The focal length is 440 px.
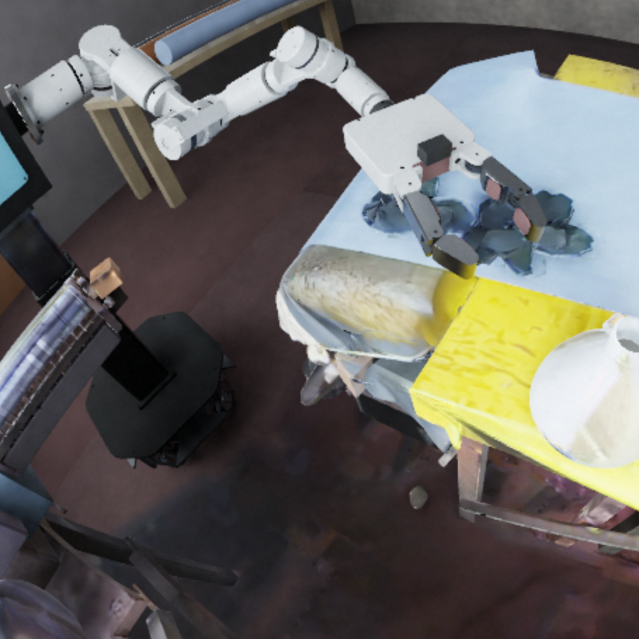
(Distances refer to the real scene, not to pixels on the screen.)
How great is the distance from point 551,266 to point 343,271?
1.021 feet

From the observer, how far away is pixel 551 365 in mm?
421

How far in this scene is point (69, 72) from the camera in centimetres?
79.5

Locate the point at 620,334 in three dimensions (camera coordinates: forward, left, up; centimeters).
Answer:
(34.4, -28.1, -1.6)

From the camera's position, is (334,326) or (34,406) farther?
(334,326)

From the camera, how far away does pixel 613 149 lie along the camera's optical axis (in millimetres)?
677

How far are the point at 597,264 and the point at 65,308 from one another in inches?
26.24

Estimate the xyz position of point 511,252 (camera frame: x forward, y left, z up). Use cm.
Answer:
(48.9, -23.1, 8.2)

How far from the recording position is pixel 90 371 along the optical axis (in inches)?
21.63

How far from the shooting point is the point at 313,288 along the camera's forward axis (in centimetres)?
69.9

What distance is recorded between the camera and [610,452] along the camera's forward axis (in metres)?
0.349

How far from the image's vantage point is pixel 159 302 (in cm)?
207.7

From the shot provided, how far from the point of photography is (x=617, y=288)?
0.494 m

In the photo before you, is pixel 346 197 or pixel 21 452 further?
pixel 346 197

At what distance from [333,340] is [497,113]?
1.923 feet

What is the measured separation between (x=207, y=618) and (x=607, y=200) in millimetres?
1032
